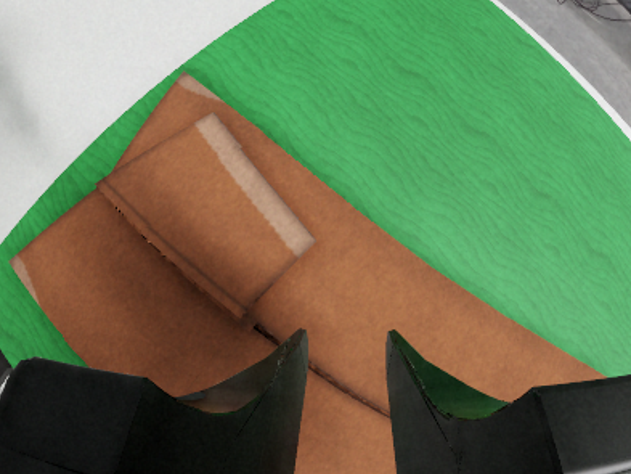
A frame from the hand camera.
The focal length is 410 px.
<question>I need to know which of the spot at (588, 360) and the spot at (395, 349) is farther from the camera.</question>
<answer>The spot at (588, 360)</answer>
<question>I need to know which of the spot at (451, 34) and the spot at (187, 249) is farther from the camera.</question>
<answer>The spot at (451, 34)</answer>
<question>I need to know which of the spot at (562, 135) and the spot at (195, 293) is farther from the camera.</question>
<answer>The spot at (562, 135)</answer>
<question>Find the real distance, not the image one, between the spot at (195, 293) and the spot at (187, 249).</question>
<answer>2.5 cm</answer>
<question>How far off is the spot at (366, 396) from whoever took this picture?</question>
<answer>21.2 cm</answer>
